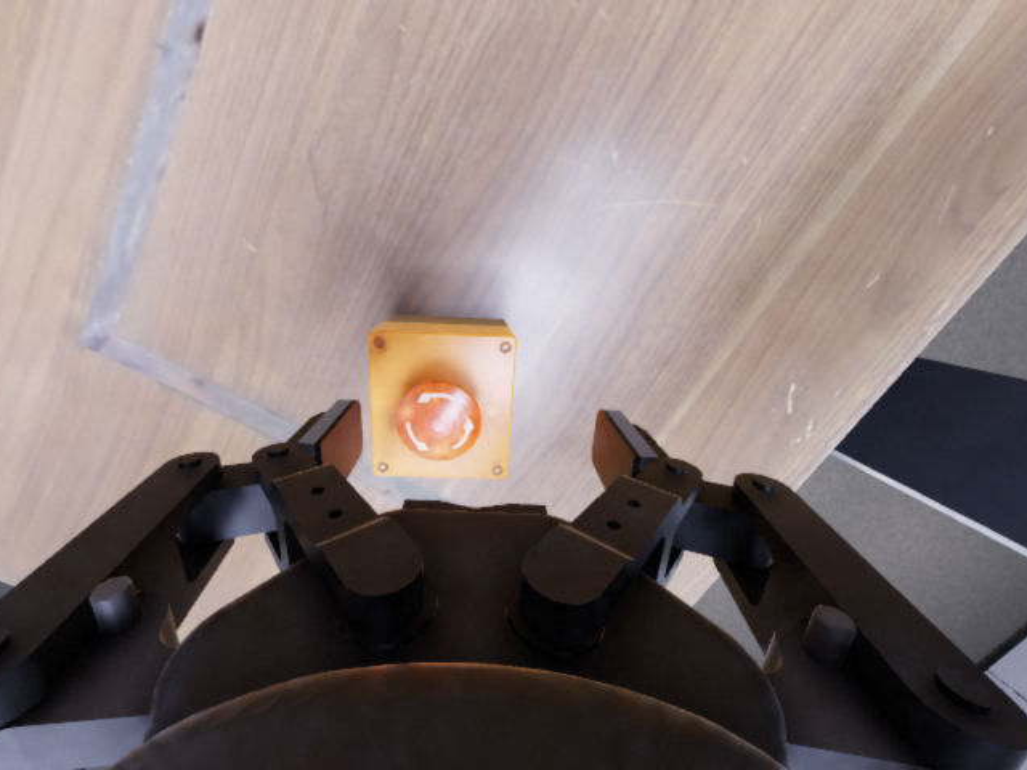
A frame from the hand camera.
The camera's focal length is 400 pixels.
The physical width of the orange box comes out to 70 millimetres.
